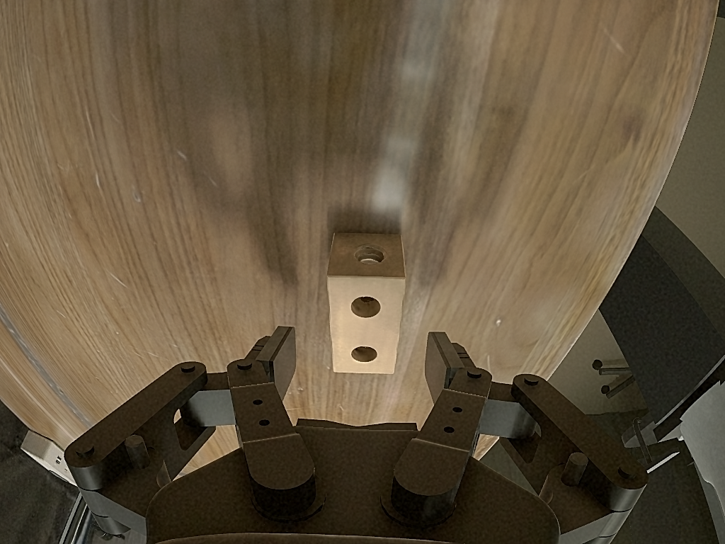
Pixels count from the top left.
Prompt: Is the spot at pixel (x=190, y=287) more in the foreground than the wooden block at (x=355, y=261)? (yes/no)
Response: no

Prompt: Less than 8 inches from the camera: is that where the spot at pixel (x=291, y=219) is? (yes/no)
Response: yes

Prompt: Which one is closer up, the spot at pixel (x=81, y=190) or the spot at pixel (x=34, y=54)? Reply in plain English.
Response: From the camera's viewpoint, the closer of the spot at pixel (x=81, y=190) and the spot at pixel (x=34, y=54) is the spot at pixel (x=34, y=54).

Prompt: Is the spot at pixel (x=634, y=276) in front of the spot at pixel (x=636, y=180), as seen from the camera? (yes/no)
Response: no

Prompt: Find the depth of the spot at pixel (x=687, y=214). I need it in inches. Reply in plain English.
Response: The scene depth at the spot at pixel (x=687, y=214) is 41.7 inches.

Prompt: distance between the wooden block at (x=355, y=261) and the spot at pixel (x=687, y=214)? I need it in inches. Reply in plain English.
Response: In the real scene, the wooden block at (x=355, y=261) and the spot at pixel (x=687, y=214) are separated by 64.9 inches, point to point.

Prompt: how far the spot at pixel (x=636, y=180) from the spot at pixel (x=81, y=190)
I need it in inches. Reply in plain English.
Response: The spot at pixel (x=636, y=180) and the spot at pixel (x=81, y=190) sit about 10.6 inches from each other.

